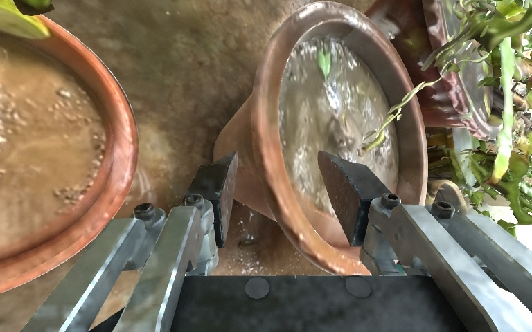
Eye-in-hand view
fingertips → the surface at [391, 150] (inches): 9.6
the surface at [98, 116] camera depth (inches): 8.1
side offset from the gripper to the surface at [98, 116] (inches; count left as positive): 5.8
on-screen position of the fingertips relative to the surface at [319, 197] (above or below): above
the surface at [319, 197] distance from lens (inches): 9.1
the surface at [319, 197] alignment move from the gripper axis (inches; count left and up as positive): [-1.8, -2.9]
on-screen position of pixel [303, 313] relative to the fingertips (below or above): below
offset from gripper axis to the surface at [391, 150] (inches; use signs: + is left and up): [-6.4, -2.6]
